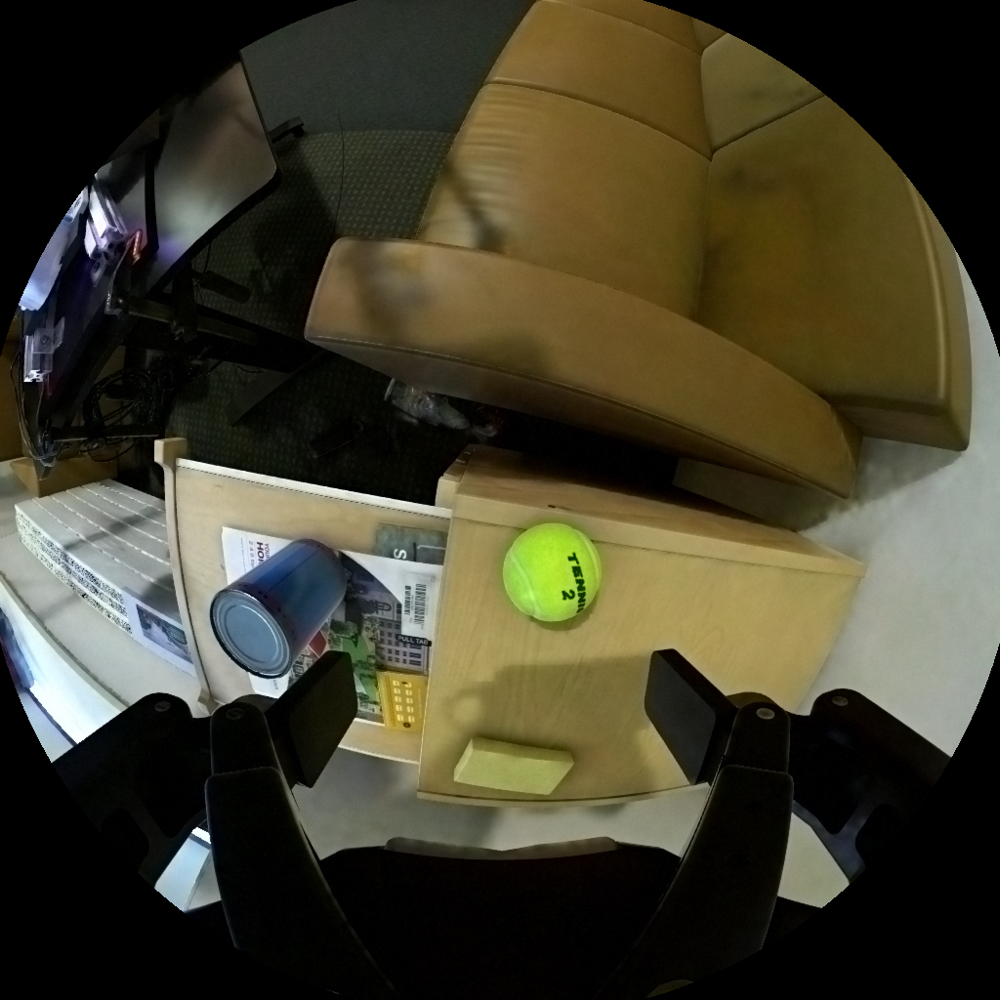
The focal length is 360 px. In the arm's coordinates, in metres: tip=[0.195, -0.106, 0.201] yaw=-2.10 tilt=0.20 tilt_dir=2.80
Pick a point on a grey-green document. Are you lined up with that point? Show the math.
Grey-green document: at (416, 548)
Going straight down, the gripper lands at: (492, 523)
Error right in the image ≈ -0.064 m
Error up in the image ≈ -0.031 m
Image right, in the arm's axes = (cos(yaw), sin(yaw)) = (cos(-2.10), sin(-2.10)) = (-0.505, -0.863)
Image up, in the arm's axes = (-sin(yaw), cos(yaw)) = (0.863, -0.505)
Move = error right × image right + error up × image up = -0.064 × (-0.505, -0.863) + (-0.031) × (0.863, -0.505) = (0.006, 0.071) m
Target = tip + move = (0.195, -0.106) + (0.006, 0.071) = (0.201, -0.035) m
Distance to move = √(0.006² + 0.071²) = 0.071 m
Lined up (within 0.02 m)? 0.071 ≥ 0.02, so no
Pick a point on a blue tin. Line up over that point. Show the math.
Blue tin: at (272, 592)
Going straight down, the gripper lands at: (492, 523)
Error right in the image ≈ -0.149 m
Error up in the image ≈ -0.029 m
Image right, in the arm's axes = (cos(yaw), sin(yaw)) = (cos(-2.10), sin(-2.10)) = (-0.505, -0.863)
Image up, in the arm's axes = (-sin(yaw), cos(yaw)) = (0.863, -0.505)
Move = error right × image right + error up × image up = -0.149 × (-0.505, -0.863) + (-0.029) × (0.863, -0.505) = (0.050, 0.143) m
Target = tip + move = (0.195, -0.106) + (0.050, 0.143) = (0.245, 0.037) m
Distance to move = √(0.050² + 0.143²) = 0.151 m
Lined up before the move (within 0.02 m)? 0.151 ≥ 0.02, so no
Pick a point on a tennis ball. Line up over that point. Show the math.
Tennis ball: at (549, 553)
Going straight down, the gripper lands at: (492, 523)
Error right in the image ≈ 0.032 m
Error up in the image ≈ -0.002 m
Image right, in the arm's axes = (cos(yaw), sin(yaw)) = (cos(-2.10), sin(-2.10)) = (-0.505, -0.863)
Image up, in the arm's axes = (-sin(yaw), cos(yaw)) = (0.863, -0.505)
Move = error right × image right + error up × image up = 0.032 × (-0.505, -0.863) + (-0.002) × (0.863, -0.505) = (-0.018, -0.027) m
Target = tip + move = (0.195, -0.106) + (-0.018, -0.027) = (0.177, -0.133) m
Distance to move = √((-0.018)² + (-0.027)²) = 0.032 m
Lined up before the move (within 0.02 m)? 0.032 ≥ 0.02, so no
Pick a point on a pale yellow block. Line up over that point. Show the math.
Pale yellow block: at (527, 769)
Going straight down, the gripper lands at: (492, 523)
Error right in the image ≈ 0.033 m
Error up in the image ≈ -0.264 m
Image right, in the arm's axes = (cos(yaw), sin(yaw)) = (cos(-2.10), sin(-2.10)) = (-0.505, -0.863)
Image up, in the arm's axes = (-sin(yaw), cos(yaw)) = (0.863, -0.505)
Move = error right × image right + error up × image up = 0.033 × (-0.505, -0.863) + (-0.264) × (0.863, -0.505) = (-0.244, 0.105) m
Target = tip + move = (0.195, -0.106) + (-0.244, 0.105) = (-0.049, -0.001) m
Distance to move = √((-0.244)² + 0.105²) = 0.266 m
Lined up before the move (within 0.02 m)? 0.266 ≥ 0.02, so no
